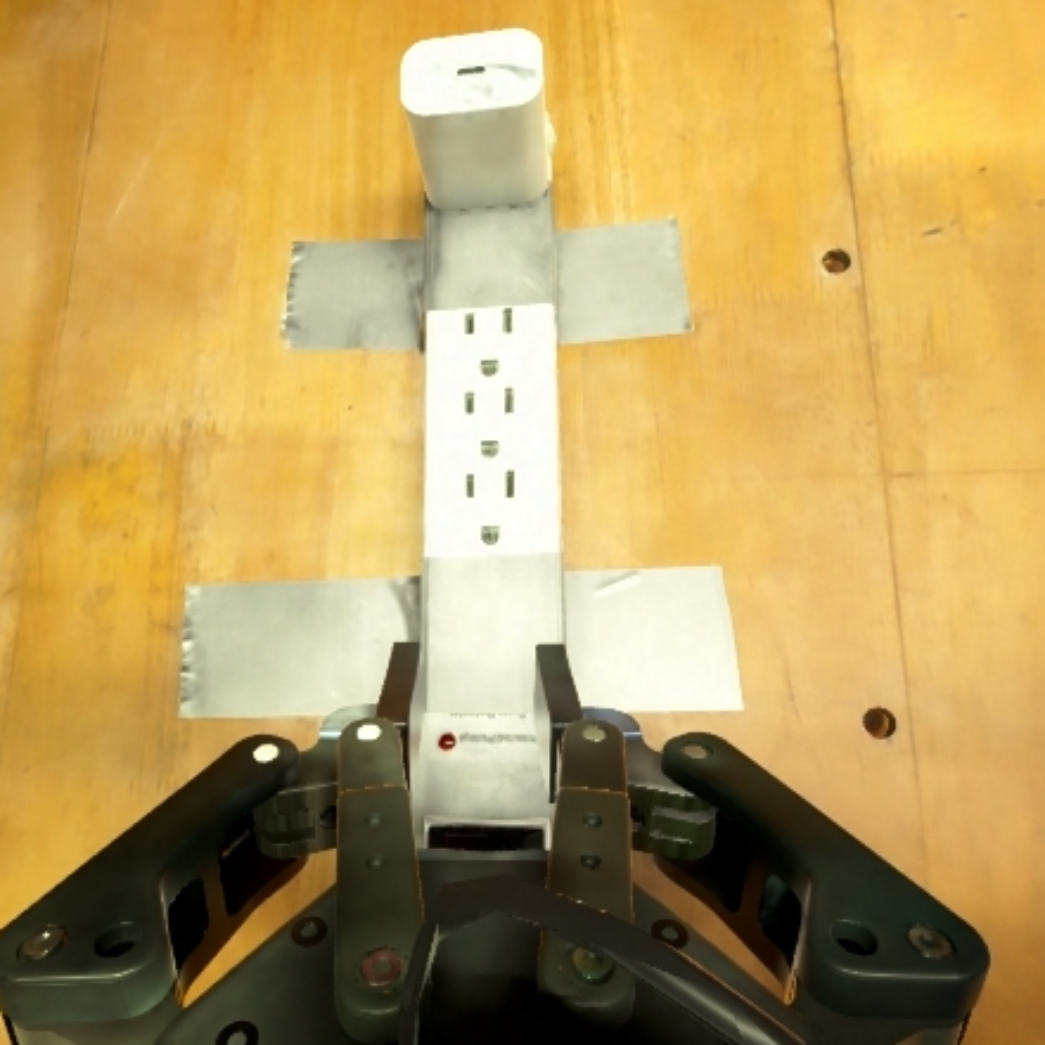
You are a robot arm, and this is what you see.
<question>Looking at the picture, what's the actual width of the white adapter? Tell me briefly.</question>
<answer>Approximately 41 mm.</answer>
